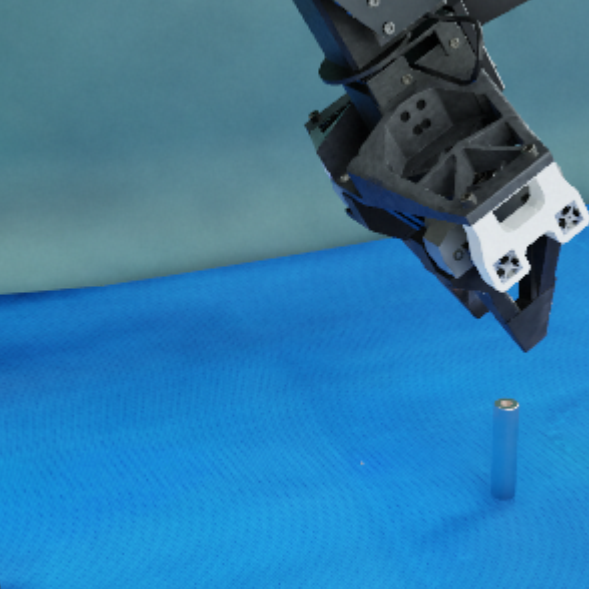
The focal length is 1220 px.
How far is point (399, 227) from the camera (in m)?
0.544
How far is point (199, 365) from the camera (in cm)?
73.7
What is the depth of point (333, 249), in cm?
91.5
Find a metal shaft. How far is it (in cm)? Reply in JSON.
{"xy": [505, 429], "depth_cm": 57.4}
